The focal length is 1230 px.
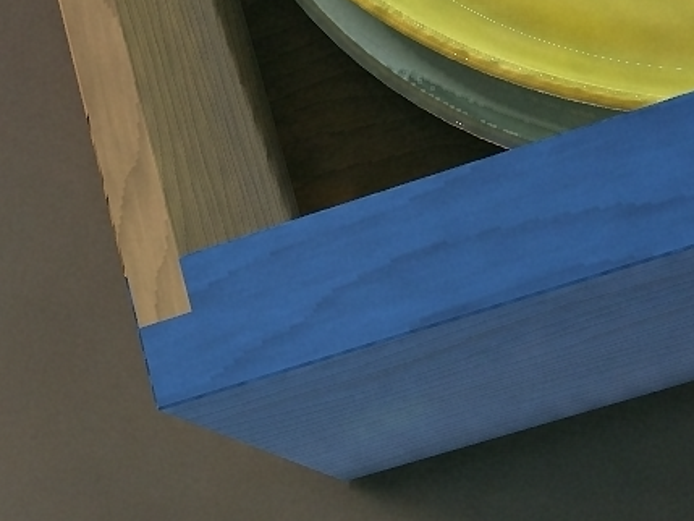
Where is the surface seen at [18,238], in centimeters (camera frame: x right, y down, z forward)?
(-6.5, -0.4, 24.1)

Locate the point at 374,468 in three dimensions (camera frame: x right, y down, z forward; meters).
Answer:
(0.005, 0.036, 0.211)

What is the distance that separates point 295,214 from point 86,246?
0.046m

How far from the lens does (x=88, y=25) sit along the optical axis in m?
0.126

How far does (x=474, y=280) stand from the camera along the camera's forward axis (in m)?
0.113

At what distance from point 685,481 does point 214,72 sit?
10.6 centimetres

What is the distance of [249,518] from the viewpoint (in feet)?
0.723

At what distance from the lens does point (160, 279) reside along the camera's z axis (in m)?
0.118

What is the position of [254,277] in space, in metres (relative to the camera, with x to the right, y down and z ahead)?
(-0.009, 0.002, 0.116)

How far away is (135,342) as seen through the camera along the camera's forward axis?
23.2 cm

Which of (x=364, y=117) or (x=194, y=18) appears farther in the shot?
(x=364, y=117)

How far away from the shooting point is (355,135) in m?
0.228

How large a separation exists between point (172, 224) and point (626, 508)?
4.76 inches

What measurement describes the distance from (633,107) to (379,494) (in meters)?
0.087

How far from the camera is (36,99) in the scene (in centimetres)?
24.8

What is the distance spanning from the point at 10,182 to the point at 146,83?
0.413 feet

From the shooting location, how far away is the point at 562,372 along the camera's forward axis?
0.162 m

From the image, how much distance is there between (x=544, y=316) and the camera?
122 millimetres

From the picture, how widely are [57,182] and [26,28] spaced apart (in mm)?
34
